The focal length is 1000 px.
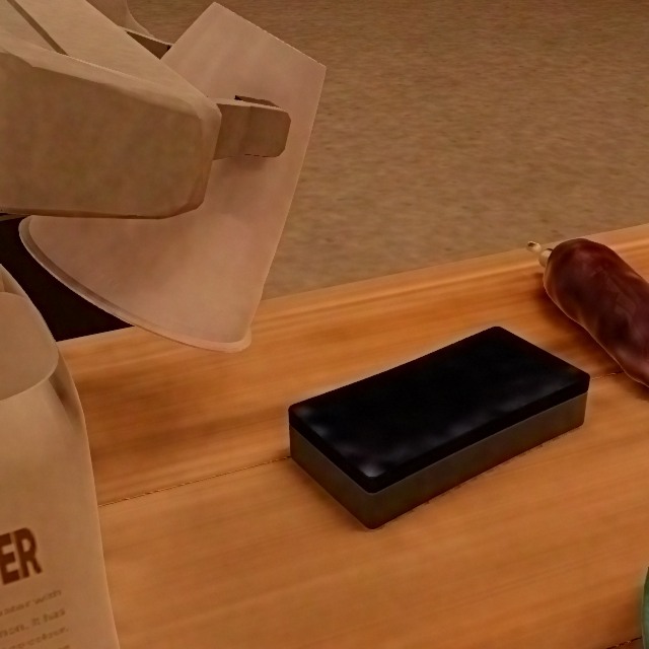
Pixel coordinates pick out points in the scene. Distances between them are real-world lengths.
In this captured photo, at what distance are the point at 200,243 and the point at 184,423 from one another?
12.7 centimetres

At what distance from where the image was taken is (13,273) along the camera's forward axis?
0.72m

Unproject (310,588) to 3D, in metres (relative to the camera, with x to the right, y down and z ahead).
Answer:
(-0.005, 0.100, 0.377)

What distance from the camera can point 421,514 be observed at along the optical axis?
413 millimetres

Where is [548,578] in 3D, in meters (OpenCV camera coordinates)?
(0.085, 0.096, 0.379)

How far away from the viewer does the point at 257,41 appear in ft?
1.22

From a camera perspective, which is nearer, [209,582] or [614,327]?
[209,582]

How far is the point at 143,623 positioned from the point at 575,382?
21.4 centimetres

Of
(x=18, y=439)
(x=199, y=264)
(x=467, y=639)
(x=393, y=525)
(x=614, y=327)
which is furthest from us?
(x=614, y=327)

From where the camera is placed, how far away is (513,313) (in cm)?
56.3

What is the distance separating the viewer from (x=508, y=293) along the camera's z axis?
0.58m

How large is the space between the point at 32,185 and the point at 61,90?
28 millimetres

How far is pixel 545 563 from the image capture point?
38.6 cm

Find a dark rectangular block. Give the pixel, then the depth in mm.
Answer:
(461,415), 426 mm

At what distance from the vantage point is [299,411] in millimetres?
432

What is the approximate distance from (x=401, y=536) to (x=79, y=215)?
0.19 meters

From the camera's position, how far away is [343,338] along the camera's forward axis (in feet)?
1.78

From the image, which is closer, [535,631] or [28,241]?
[535,631]
